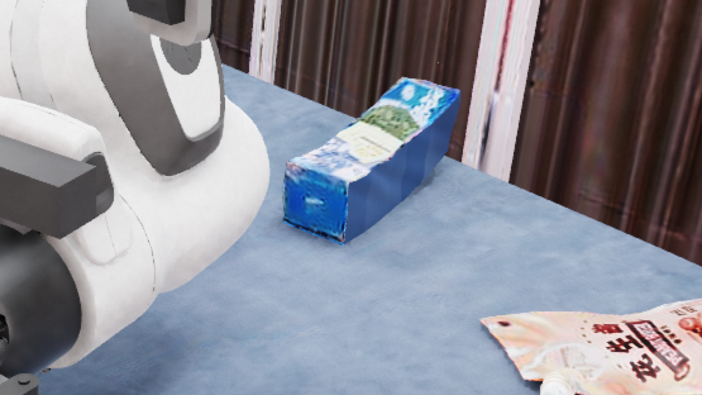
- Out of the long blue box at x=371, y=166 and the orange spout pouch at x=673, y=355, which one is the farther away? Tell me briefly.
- The long blue box.
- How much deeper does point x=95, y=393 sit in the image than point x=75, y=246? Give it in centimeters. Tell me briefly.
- That's about 12.0 cm.
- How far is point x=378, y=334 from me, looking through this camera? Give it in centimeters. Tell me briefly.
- 78.1 cm from the camera.
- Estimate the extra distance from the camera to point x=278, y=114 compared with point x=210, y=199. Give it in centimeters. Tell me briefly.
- About 43.9 cm further away.
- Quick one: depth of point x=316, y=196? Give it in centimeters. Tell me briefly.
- I'd estimate 87.9 cm.
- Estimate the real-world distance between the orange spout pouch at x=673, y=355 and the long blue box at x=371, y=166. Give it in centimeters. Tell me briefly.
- ~25.2 cm
